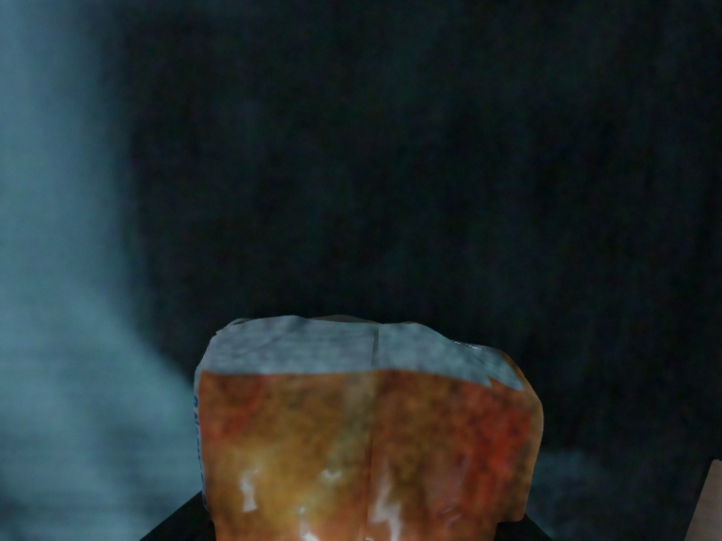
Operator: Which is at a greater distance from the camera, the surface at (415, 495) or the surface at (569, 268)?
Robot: the surface at (569, 268)
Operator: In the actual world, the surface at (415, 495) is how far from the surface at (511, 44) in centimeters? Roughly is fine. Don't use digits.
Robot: seven centimetres
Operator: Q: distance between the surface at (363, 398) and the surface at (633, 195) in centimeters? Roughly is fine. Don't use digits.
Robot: six centimetres
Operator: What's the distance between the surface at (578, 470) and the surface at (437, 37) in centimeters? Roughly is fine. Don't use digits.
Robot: ten centimetres
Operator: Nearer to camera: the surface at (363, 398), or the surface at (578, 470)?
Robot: the surface at (363, 398)
